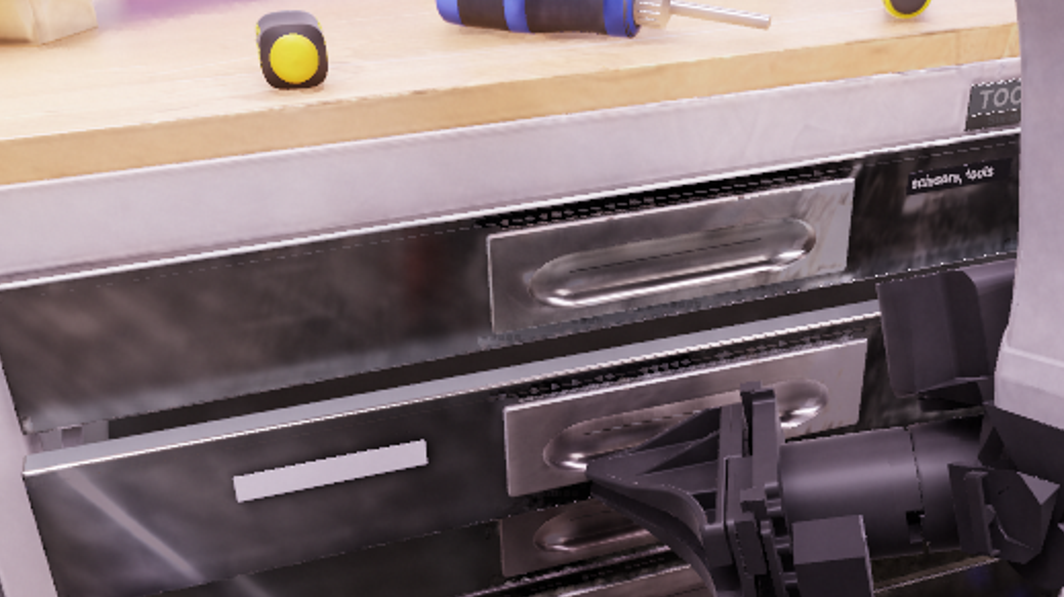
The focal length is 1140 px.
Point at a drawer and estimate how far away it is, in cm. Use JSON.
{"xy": [165, 304], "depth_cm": 50.9}
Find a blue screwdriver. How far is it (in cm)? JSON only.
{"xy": [566, 9], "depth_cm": 58.9}
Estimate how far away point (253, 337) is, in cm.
53.0
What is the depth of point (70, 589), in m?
0.527
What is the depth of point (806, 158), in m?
0.587
